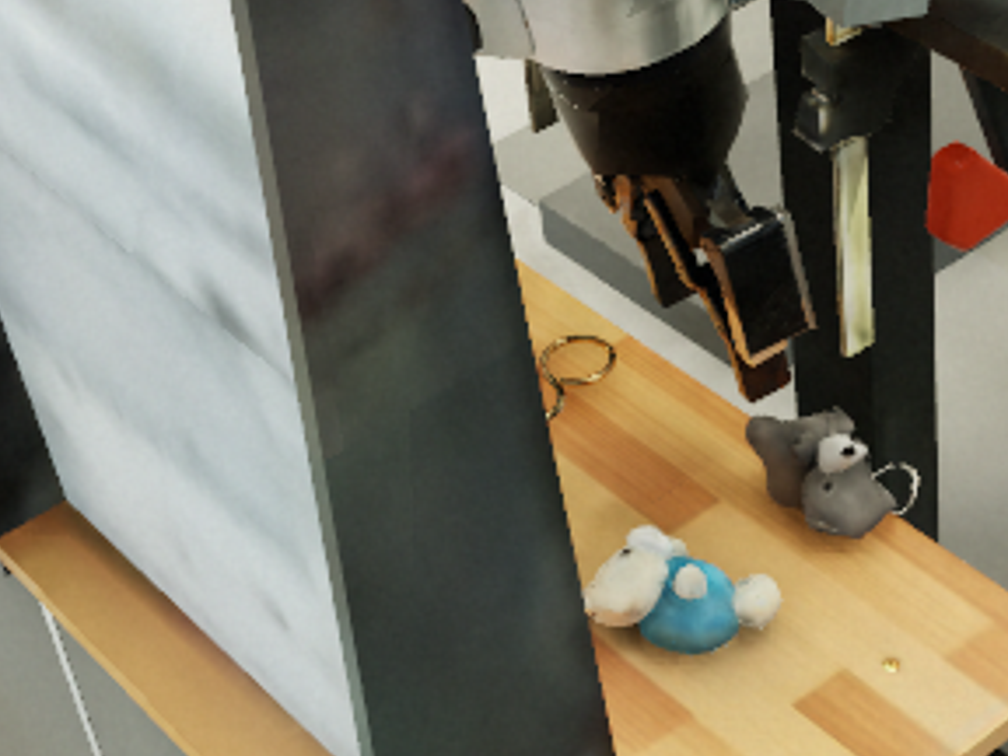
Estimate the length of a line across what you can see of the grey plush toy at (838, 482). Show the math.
True size ≈ 6.7 cm
Edge pixels: (761, 416), (881, 519)
Apparent size = √((881 - 761)² + (519 - 416)²) = 158 px
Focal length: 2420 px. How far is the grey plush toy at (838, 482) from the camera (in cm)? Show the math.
Depth = focal length · true size / apparent size = 2420 · 6.7 / 158 = 102.6 cm
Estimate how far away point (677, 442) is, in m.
1.088
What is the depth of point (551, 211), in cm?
213.7
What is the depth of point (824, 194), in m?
1.382
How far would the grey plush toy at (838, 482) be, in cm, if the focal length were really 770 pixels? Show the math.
Depth = focal length · true size / apparent size = 770 · 6.7 / 158 = 32.7 cm
